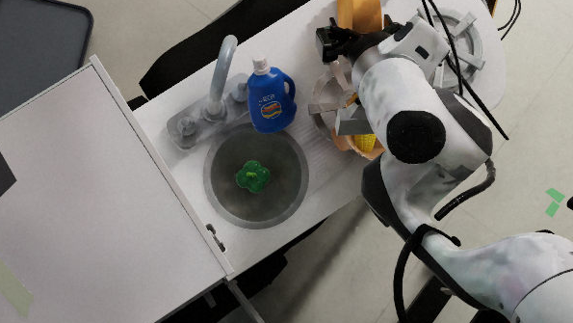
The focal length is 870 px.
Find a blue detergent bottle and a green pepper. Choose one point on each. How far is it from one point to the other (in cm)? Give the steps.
Blue detergent bottle: at (272, 115), depth: about 129.9 cm
Green pepper: at (253, 174), depth: about 133.1 cm
Difference in the image plane: about 9.2 cm
Depth difference = 133.1 - 129.9 = 3.2 cm
Total distance = sqrt(difference in the image plane^2 + depth difference^2) = sqrt(9.2^2 + 3.2^2) = 9.7 cm
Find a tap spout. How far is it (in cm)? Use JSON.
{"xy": [227, 49], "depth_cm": 120.5}
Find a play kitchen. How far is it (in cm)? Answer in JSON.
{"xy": [79, 164], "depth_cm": 95.6}
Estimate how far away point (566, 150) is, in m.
2.294
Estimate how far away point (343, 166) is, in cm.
135.3
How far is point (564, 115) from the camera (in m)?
2.307
